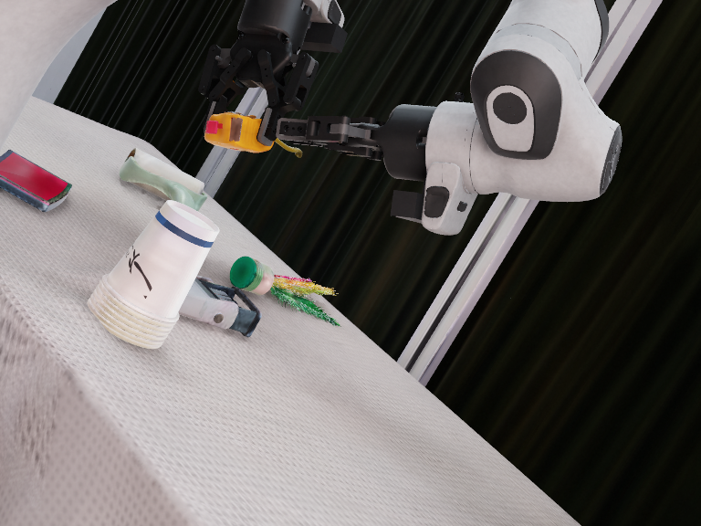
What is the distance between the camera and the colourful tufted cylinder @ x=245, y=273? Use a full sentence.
The camera sees the colourful tufted cylinder @ x=245, y=273 at a depth of 1.54 metres.
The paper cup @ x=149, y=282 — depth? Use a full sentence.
The paper cup @ x=149, y=282 appears at a camera distance of 1.17 metres.
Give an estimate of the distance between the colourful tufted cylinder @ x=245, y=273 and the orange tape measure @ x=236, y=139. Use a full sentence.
The orange tape measure @ x=236, y=139 lies at a distance from the colourful tufted cylinder @ x=245, y=273 of about 0.16 metres.
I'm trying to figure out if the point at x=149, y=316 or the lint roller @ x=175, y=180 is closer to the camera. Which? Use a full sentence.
Between the point at x=149, y=316 and the lint roller @ x=175, y=180, the one more in the foreground is the point at x=149, y=316.
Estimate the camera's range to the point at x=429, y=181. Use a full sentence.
Measured from the camera, the point at x=429, y=181 is 1.35 metres away.
